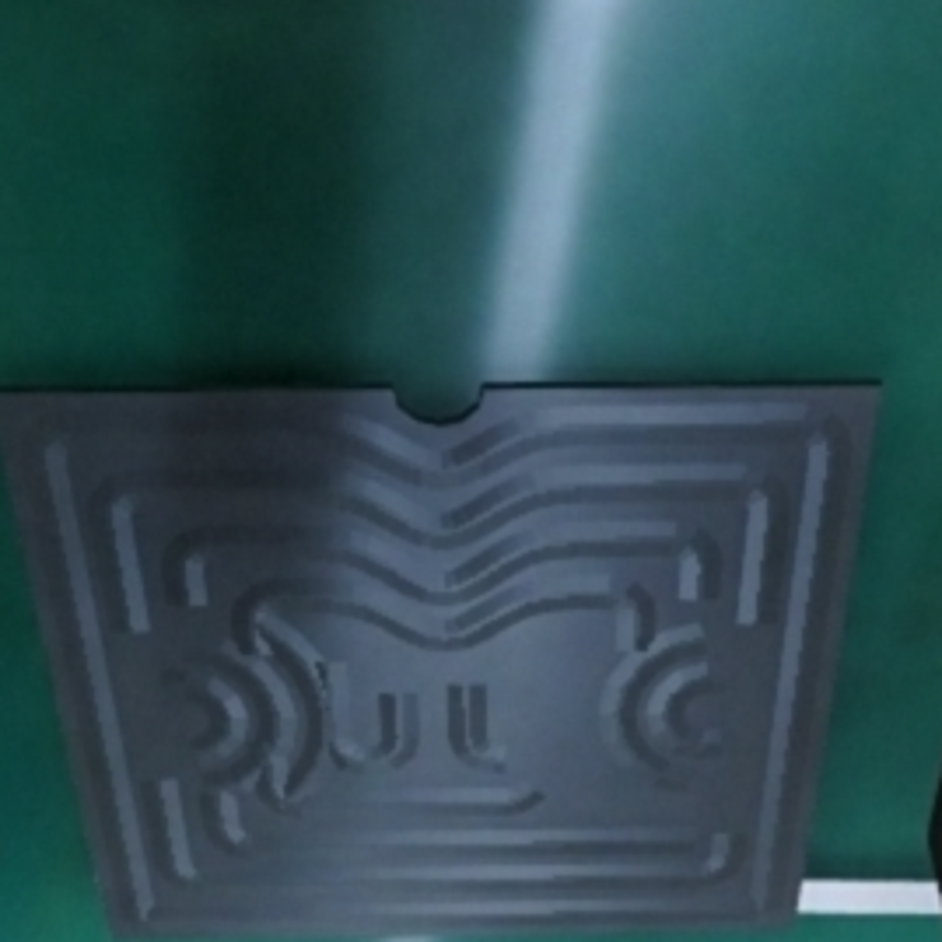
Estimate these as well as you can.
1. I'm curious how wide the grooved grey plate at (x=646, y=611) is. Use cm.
8.0 centimeters
